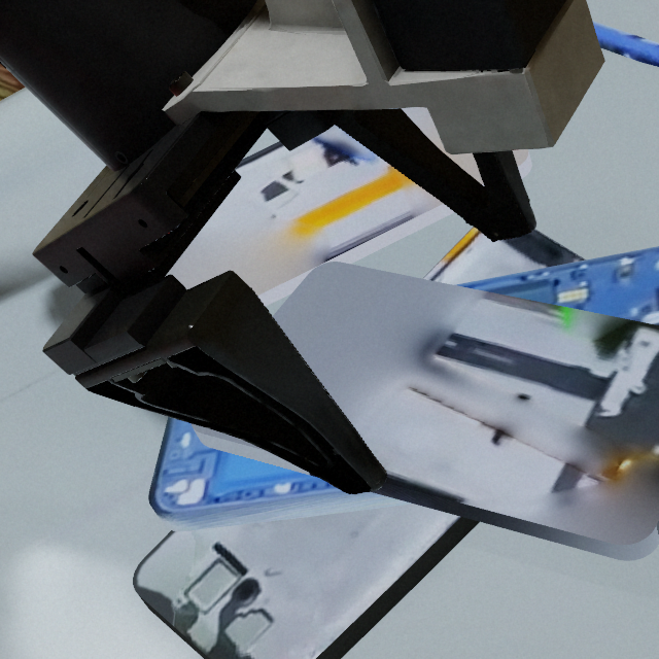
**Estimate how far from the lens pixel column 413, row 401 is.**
15.1 inches.

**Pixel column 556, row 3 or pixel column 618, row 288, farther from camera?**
Pixel column 618, row 288.

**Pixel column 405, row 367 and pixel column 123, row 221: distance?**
4.7 inches.

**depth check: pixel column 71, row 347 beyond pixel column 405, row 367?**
No.

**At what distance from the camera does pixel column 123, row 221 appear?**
11.9 inches.

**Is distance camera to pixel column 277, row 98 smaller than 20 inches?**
Yes.

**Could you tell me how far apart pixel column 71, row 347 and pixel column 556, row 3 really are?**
5.5 inches.

